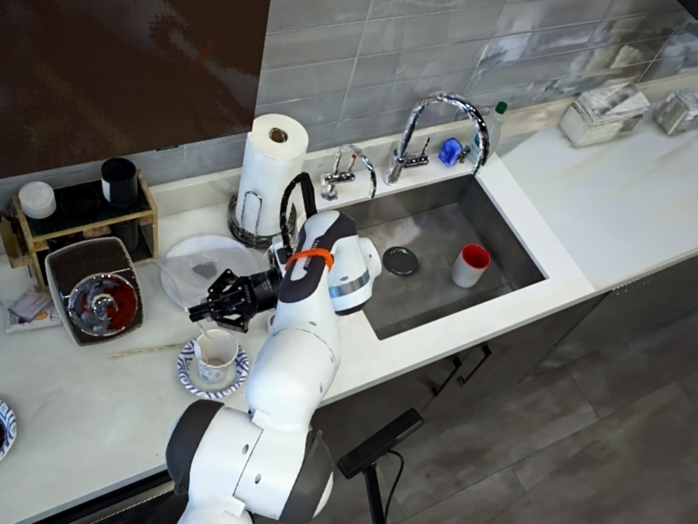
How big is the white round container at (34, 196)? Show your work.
Physical size ≈ 7.7 cm
Opposite edges: (33, 181), (42, 218)
Apparent size = √((42 − 33)² + (218 − 181)²) = 38 px
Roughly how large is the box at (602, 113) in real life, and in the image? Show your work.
Physical size ≈ 29.6 cm
Opposite edges: (559, 124), (649, 103)
Apparent size = √((649 − 559)² + (124 − 103)²) = 92 px
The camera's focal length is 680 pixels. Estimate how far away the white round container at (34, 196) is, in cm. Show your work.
Distance = focal length × physical size / apparent size = 680 × 7.7 / 38 = 137.8 cm
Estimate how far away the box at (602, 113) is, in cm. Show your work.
Distance = focal length × physical size / apparent size = 680 × 29.6 / 92 = 218.8 cm
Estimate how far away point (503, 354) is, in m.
2.048
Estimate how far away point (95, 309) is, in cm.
133.1
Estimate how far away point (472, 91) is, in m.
1.932
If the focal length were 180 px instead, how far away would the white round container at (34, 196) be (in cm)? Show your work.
Distance = focal length × physical size / apparent size = 180 × 7.7 / 38 = 36.5 cm
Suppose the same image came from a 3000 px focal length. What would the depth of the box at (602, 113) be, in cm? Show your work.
Distance = focal length × physical size / apparent size = 3000 × 29.6 / 92 = 965.2 cm
